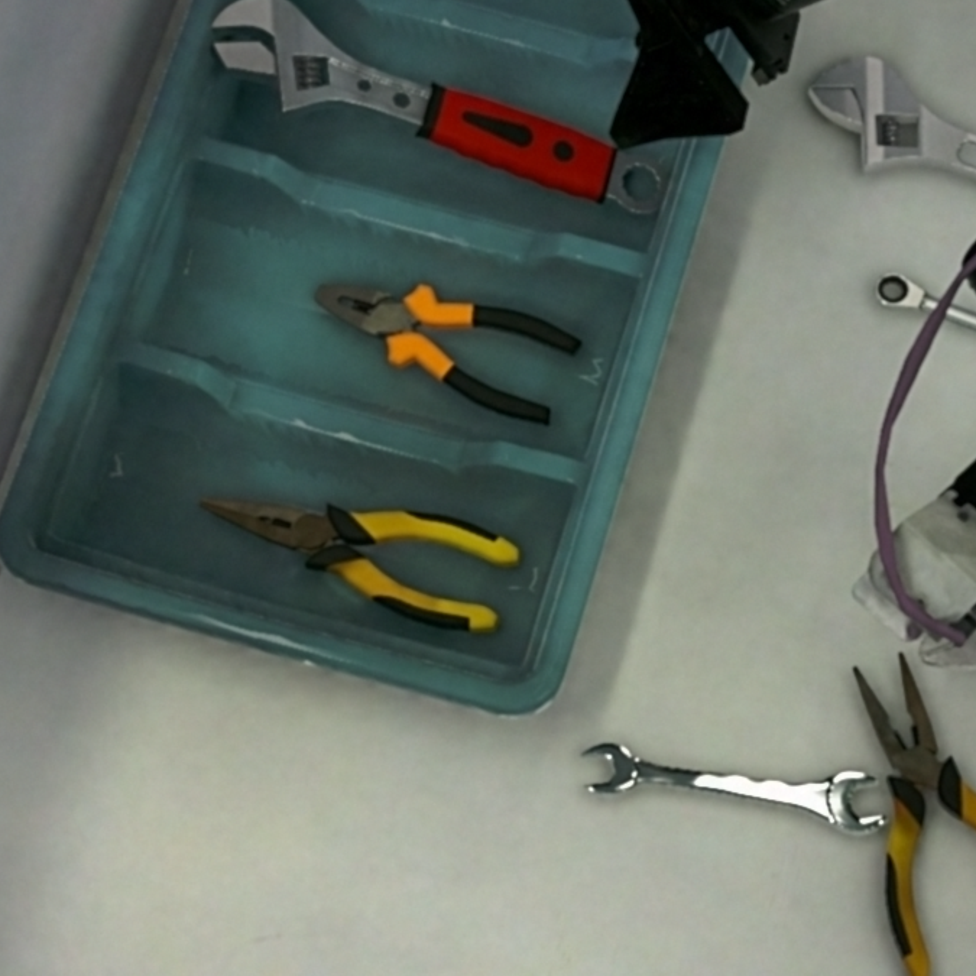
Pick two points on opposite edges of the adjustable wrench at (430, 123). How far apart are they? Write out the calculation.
Physical size ~ 25.7 cm
Edge pixels: (209, 28), (646, 217)
Size in the image = sqrt((646 - 209)**2 + (217 - 28)**2) = 476 px
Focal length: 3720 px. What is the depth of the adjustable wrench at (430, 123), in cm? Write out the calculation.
Depth = focal length * physical size / size in the image = 3720 * 25.7 / 476 = 200.8 cm
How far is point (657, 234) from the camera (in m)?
1.970
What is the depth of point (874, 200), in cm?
204.7
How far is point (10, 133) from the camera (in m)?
1.825
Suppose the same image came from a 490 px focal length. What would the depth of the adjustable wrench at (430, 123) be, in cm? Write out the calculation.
Depth = focal length * physical size / size in the image = 490 * 25.7 / 476 = 26.5 cm
